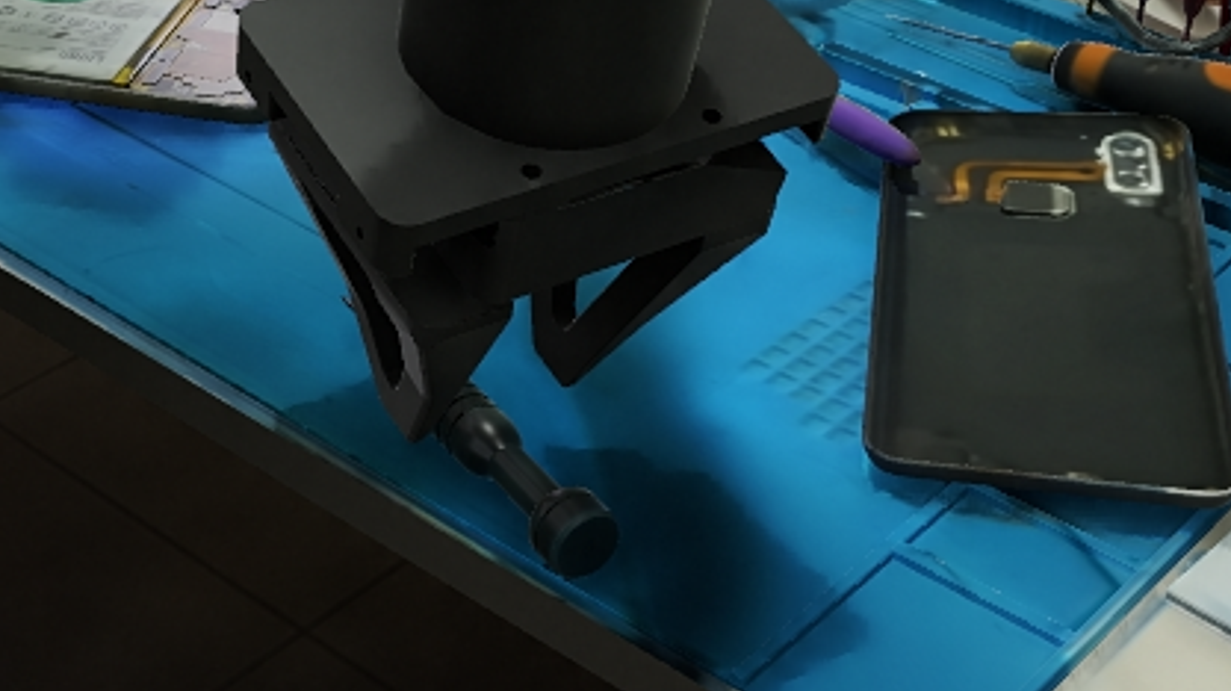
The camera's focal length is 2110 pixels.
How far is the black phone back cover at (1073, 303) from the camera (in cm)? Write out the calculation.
Real span ≈ 8.5 cm
Edges: (874, 288), (1218, 314)
Span in pixels = √((1218 - 874)² + (314 - 288)²) = 345 px
Depth = focal length · real span / span in pixels = 2110 · 8.5 / 345 = 52.0 cm
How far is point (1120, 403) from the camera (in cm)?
50.1
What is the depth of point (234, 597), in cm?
148.9
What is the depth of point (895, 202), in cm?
57.7
